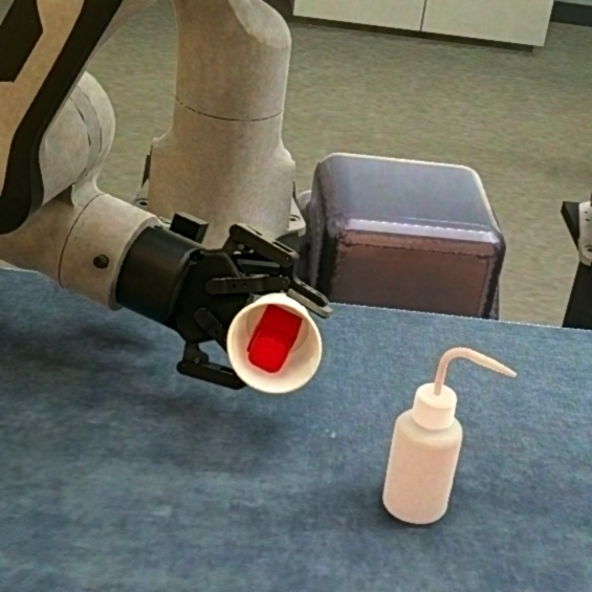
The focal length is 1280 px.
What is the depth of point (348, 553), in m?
0.97
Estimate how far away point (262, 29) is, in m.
1.21
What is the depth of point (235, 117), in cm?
125.0
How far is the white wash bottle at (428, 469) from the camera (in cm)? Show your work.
True size ≈ 5.2 cm
Endpoints: (388, 461), (453, 474)
Size in the image = √((453 - 388)² + (474 - 461)²) = 66 px
Depth = focal length × true size / size in the image = 1280 × 5.2 / 66 = 100.8 cm
